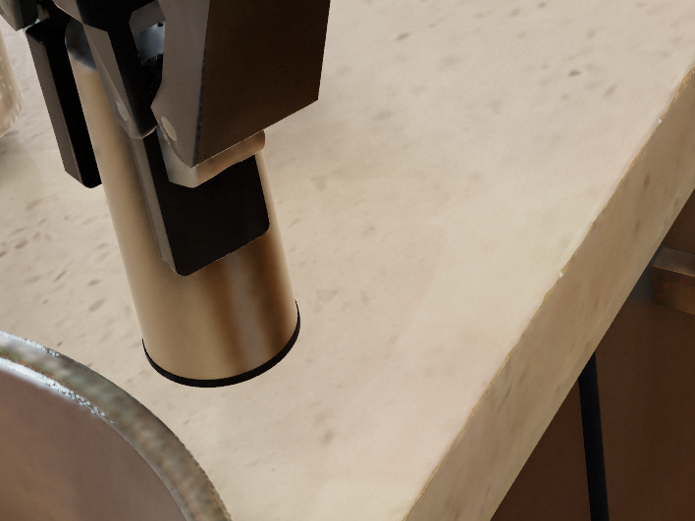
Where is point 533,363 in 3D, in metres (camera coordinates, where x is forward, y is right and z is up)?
(0.654, 0.042, -0.023)

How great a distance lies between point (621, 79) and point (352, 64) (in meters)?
0.068

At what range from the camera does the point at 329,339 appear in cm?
65.0

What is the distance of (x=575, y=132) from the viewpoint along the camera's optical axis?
69.4 cm

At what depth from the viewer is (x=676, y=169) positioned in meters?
0.712

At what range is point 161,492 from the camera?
20.37 inches

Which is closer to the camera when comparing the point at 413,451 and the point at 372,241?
the point at 413,451

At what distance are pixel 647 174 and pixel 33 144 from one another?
0.150 metres

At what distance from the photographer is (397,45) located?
0.728 meters

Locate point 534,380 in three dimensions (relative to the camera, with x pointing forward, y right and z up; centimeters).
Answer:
(65.7, 4.2, -2.7)

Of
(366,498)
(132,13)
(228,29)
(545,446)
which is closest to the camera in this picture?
(228,29)

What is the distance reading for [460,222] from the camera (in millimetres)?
675

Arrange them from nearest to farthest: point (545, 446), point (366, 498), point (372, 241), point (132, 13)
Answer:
point (132, 13), point (366, 498), point (372, 241), point (545, 446)

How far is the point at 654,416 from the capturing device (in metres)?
0.794

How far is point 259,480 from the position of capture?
2.033 ft

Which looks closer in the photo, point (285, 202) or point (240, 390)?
point (240, 390)

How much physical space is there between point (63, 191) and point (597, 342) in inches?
5.23

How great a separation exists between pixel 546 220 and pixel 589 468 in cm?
11.8

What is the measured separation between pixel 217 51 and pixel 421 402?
17.3 cm

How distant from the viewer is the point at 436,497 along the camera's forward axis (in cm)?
62.0

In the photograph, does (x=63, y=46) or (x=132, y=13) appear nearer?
(x=132, y=13)

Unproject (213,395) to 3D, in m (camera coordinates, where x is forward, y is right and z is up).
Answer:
(0.641, -0.029, -0.030)

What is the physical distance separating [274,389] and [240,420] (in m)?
0.011
